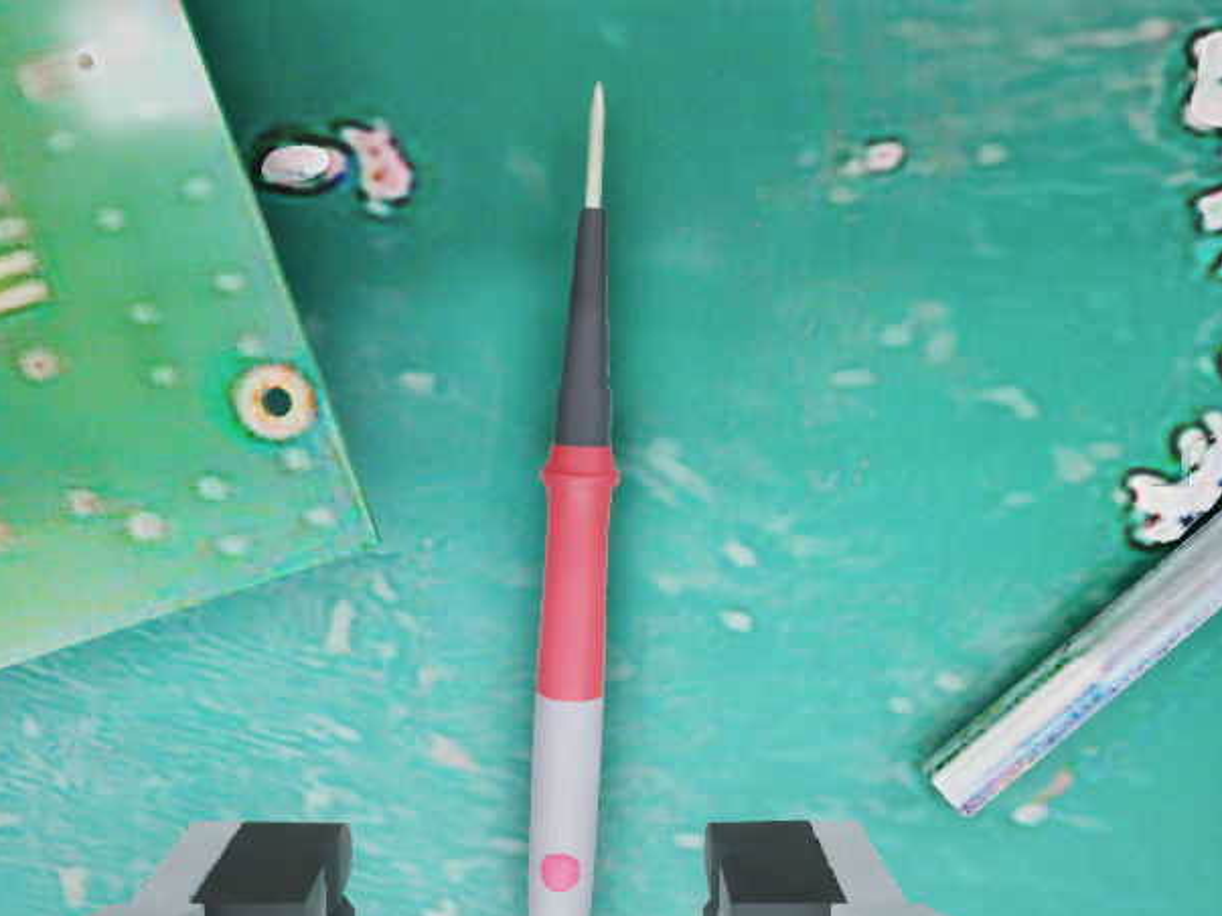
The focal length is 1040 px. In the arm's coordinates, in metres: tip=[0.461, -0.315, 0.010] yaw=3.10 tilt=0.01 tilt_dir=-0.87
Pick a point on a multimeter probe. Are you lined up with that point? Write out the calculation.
Multimeter probe: at (576, 694)
Where the gripper would land: (544, 728)
Gap right in the picture ≈ 0.005 m
Gap up in the picture ≈ 0.006 m
Picture right, in the arm's axes = (cos(yaw), sin(yaw)) = (cos(3.10), sin(3.10)) = (-0.999, 0.042)
Picture up, in the arm's axes = (-sin(yaw), cos(yaw)) = (-0.042, -0.999)
Move = gap right × picture right + gap up × picture up = 0.005 × (-0.999, 0.042) + 0.006 × (-0.042, -0.999) = (-0.005, -0.006) m
Goal = tip + move = (0.461, -0.315) + (-0.005, -0.006) = (0.456, -0.321) m
Distance to move = √((-0.005)² + (-0.006)²) = 0.008 m
Lined up (within 0.02 m)? 0.008 < 0.02, so yes
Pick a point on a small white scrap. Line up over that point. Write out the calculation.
Small white scrap: at (1176, 515)
Where the gripper would land: (544, 728)
Gap right in the picture ≈ 0.088 m
Gap up in the picture ≈ 0.030 m
Picture right, in the arm's axes = (cos(yaw), sin(yaw)) = (cos(3.10), sin(3.10)) = (-0.999, 0.042)
Picture up, in the arm's axes = (-sin(yaw), cos(yaw)) = (-0.042, -0.999)
Move = gap right × picture right + gap up × picture up = 0.088 × (-0.999, 0.042) + 0.030 × (-0.042, -0.999) = (-0.089, -0.026) m
Goal = tip + move = (0.461, -0.315) + (-0.089, -0.026) = (0.372, -0.341) m
Distance to move = √((-0.089)² + (-0.026)²) = 0.093 m
Lined up already (within 0.02 m)? 0.093 ≥ 0.02, so no
